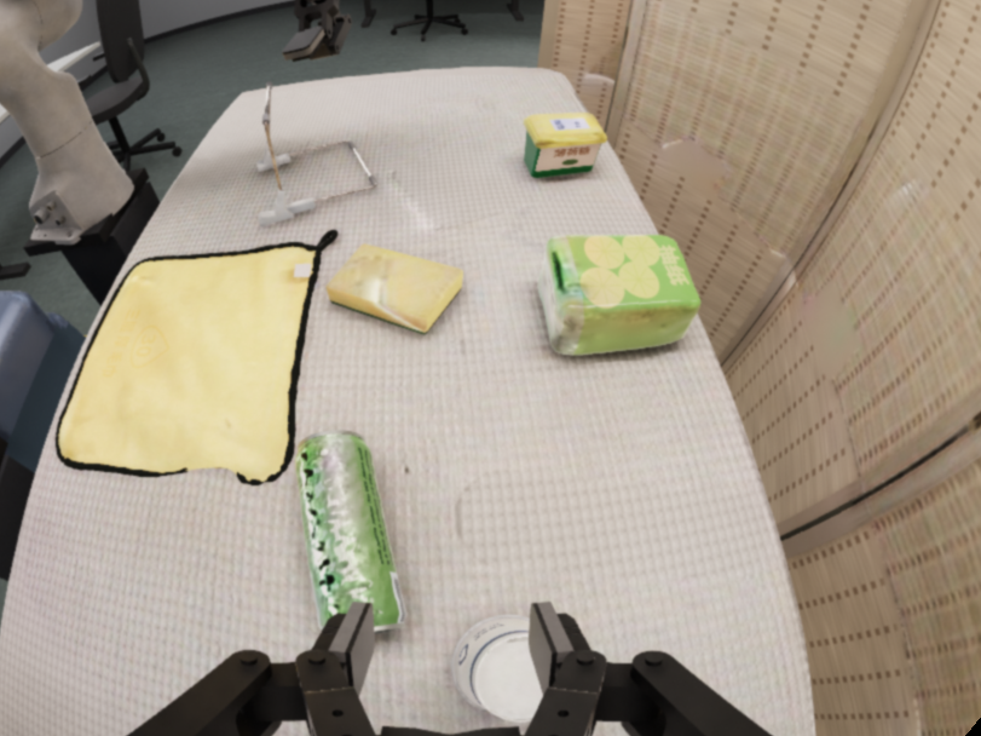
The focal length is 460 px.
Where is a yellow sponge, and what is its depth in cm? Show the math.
Position in the image: (379, 271)
Endpoints: (341, 268), (449, 304)
Size in pixels = sqrt((449 - 341)^2 + (304 - 268)^2) = 114 px
Actual size: about 11.4 cm
Depth = focal length * actual size / size in pixels = 460 * 11.4 / 114 = 46.0 cm
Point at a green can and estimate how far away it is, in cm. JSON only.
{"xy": [362, 541], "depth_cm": 25.6}
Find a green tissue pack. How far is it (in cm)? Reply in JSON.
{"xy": [647, 297], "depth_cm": 36.2}
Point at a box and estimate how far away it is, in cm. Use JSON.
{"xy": [567, 157], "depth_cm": 56.1}
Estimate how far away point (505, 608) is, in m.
0.269
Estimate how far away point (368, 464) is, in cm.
30.4
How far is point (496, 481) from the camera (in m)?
0.332
